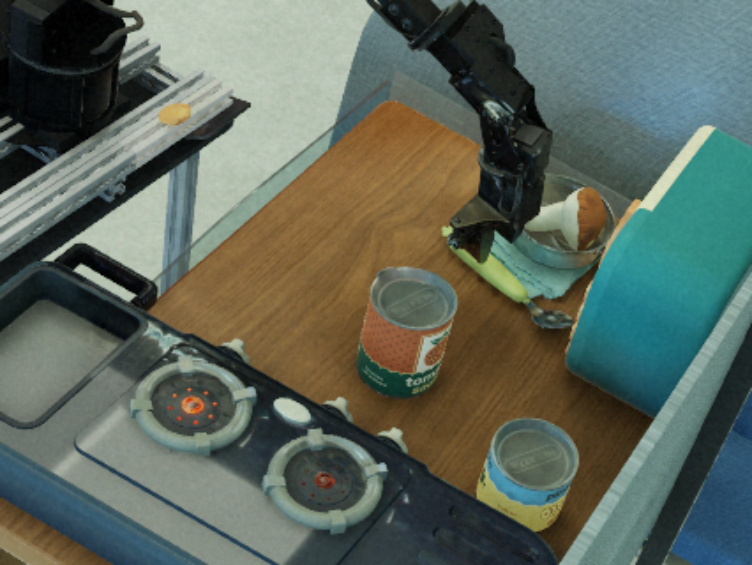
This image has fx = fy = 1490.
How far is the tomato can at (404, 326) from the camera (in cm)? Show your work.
Physical size: about 10.3 cm
Edge pixels: (385, 395), (422, 268)
Size in the image = sqrt((422 - 385)^2 + (395 - 268)^2) = 132 px
Depth = focal length * physical size / size in the image = 1490 * 10.3 / 132 = 116.3 cm
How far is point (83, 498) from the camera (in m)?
0.989
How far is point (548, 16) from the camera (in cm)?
148.3
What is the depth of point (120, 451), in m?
1.017
